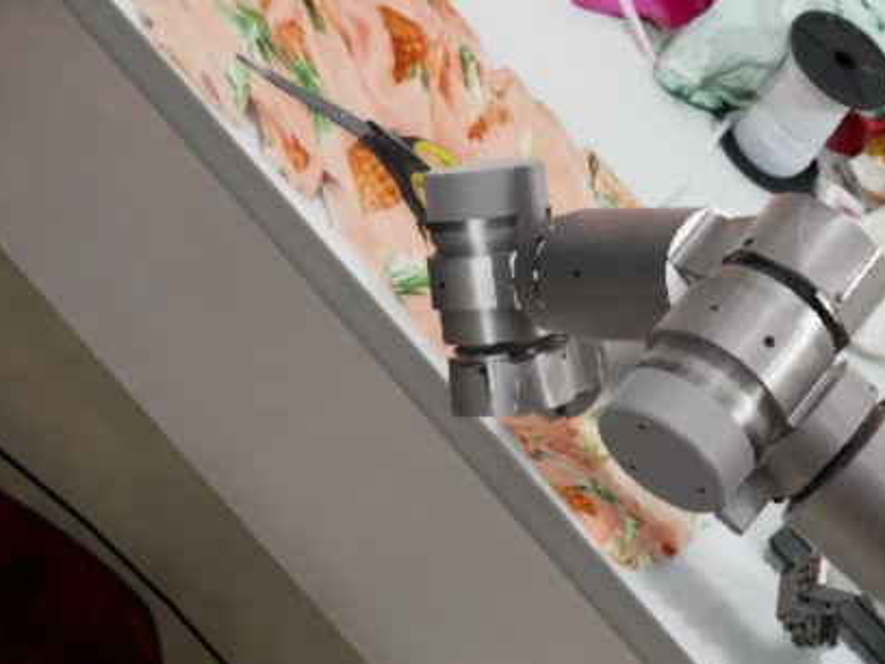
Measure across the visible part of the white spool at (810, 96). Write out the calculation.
Actual span ≈ 13.9 cm
Opposite edges: (742, 172), (867, 33)
Span in pixels = √((867 − 742)² + (172 − 33)²) = 187 px
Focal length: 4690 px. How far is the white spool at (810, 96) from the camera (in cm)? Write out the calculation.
Distance = focal length × actual span / span in pixels = 4690 × 13.9 / 187 = 348.6 cm
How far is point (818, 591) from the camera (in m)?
3.015
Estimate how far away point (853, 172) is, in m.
3.570
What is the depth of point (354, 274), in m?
3.122
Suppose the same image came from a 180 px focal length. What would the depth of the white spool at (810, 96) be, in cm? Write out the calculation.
Distance = focal length × actual span / span in pixels = 180 × 13.9 / 187 = 13.4 cm
